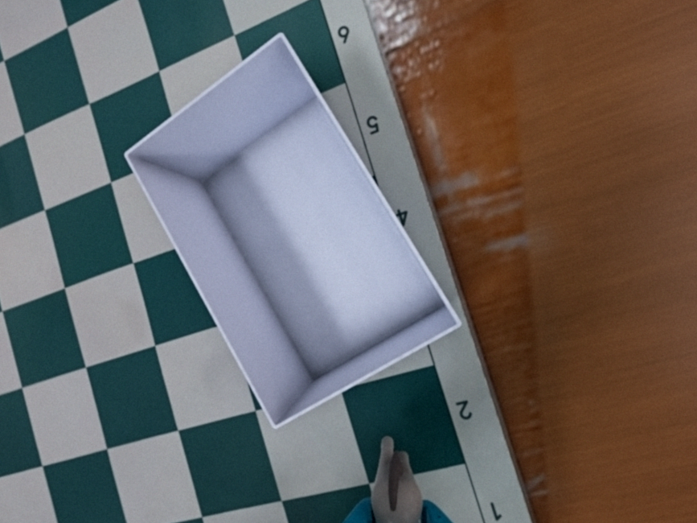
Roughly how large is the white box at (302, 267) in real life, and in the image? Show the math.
Actual size: about 15.1 cm
Opposite edges: (199, 94), (368, 377)
Apparent size = sqrt((368 - 199)^2 + (377 - 94)^2) = 330 px
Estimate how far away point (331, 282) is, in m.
0.17
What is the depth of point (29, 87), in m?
0.20
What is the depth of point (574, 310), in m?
0.15
